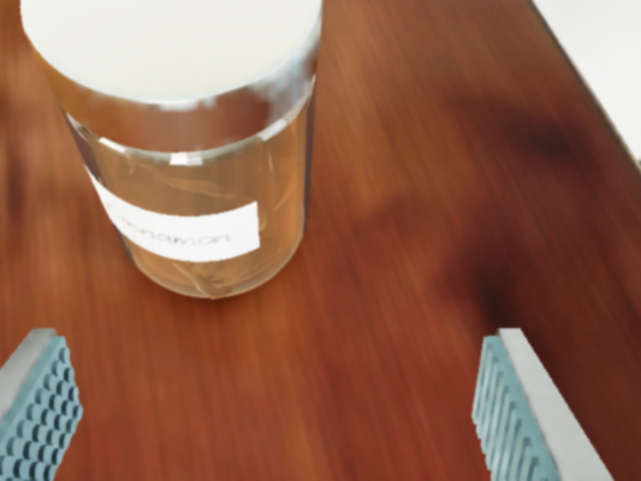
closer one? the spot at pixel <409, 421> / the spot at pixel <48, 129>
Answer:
Between the spot at pixel <409, 421> and the spot at pixel <48, 129>, the one closer to the camera is the spot at pixel <409, 421>.
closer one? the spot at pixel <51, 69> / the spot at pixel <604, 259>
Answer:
Between the spot at pixel <51, 69> and the spot at pixel <604, 259>, the one closer to the camera is the spot at pixel <51, 69>.
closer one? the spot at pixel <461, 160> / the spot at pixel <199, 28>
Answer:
Between the spot at pixel <461, 160> and the spot at pixel <199, 28>, the one closer to the camera is the spot at pixel <199, 28>.
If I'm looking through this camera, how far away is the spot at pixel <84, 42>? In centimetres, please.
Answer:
The z-distance from the camera to the spot at pixel <84, 42> is 14.9 cm.
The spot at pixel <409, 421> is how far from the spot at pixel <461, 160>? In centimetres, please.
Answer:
Between the spot at pixel <461, 160> and the spot at pixel <409, 421>, the distance is 11.9 cm.
